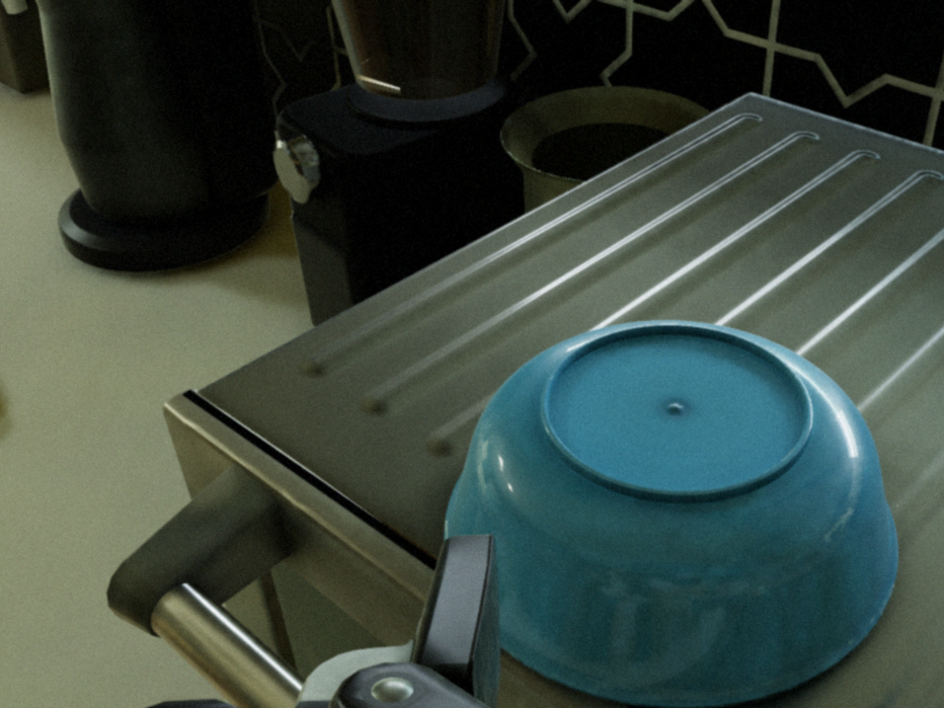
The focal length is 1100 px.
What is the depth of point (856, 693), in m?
0.25
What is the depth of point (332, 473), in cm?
30.6
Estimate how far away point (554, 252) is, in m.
0.40
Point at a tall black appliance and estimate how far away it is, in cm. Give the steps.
Position in the image: (139, 141)
Edges: (54, 118), (185, 96)
Size in the image = √((185 − 54)² + (118 − 96)²) = 133 px
True size ≈ 10.0 cm
Depth = focal length × true size ÷ size in the image = 1100 × 10.0 ÷ 133 = 82.7 cm
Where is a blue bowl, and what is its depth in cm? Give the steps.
Position in the image: (757, 497)
Edges: (445, 514), (892, 514)
Size in the image = 892 − 445 = 447 px
True size ≈ 10.8 cm
Depth = focal length × true size ÷ size in the image = 1100 × 10.8 ÷ 447 = 26.6 cm
